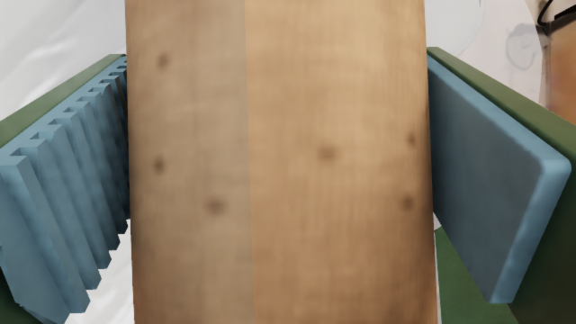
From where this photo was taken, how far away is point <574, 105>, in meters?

approximately 1.083 m

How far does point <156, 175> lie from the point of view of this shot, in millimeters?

approximately 51 mm

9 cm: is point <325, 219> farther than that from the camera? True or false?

false

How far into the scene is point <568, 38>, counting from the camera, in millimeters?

approximately 1114 mm

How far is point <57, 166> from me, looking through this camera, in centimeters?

approximately 4.6 cm

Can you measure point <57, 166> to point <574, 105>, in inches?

approximately 53.7 in

